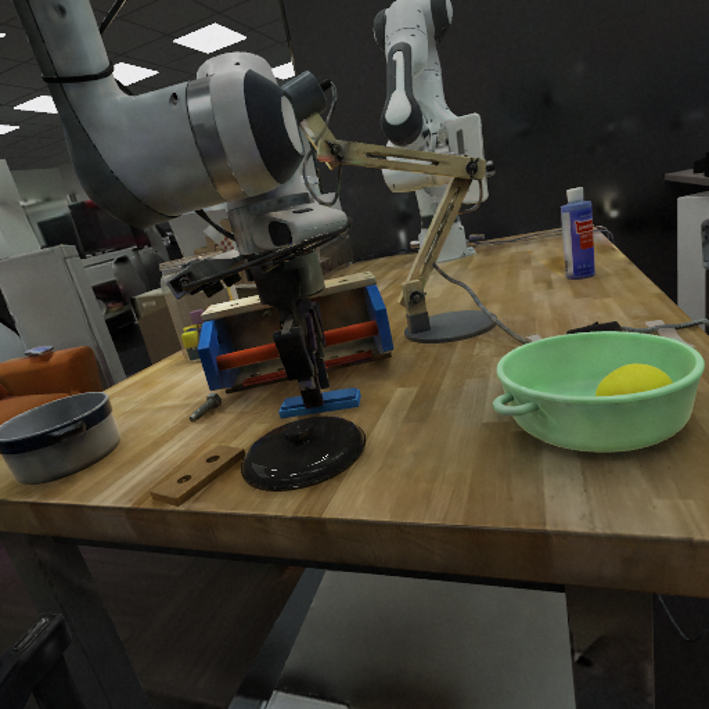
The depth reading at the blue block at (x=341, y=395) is 56.1 centimetres.
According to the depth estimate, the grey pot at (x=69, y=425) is 52.3 centimetres from the camera.
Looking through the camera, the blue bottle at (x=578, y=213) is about 86.5 centimetres away.
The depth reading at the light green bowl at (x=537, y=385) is 47.9 centimetres.
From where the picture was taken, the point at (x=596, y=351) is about 46.9 centimetres away.
